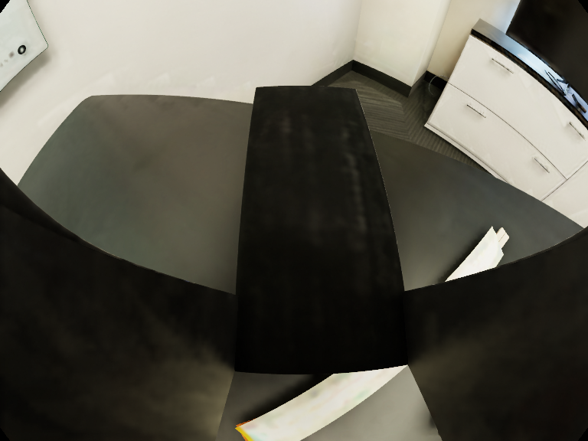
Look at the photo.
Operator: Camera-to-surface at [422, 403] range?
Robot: 3.6 inches.
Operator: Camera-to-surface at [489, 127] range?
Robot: 40.2 inches.
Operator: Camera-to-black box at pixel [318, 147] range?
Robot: 3.8 inches.
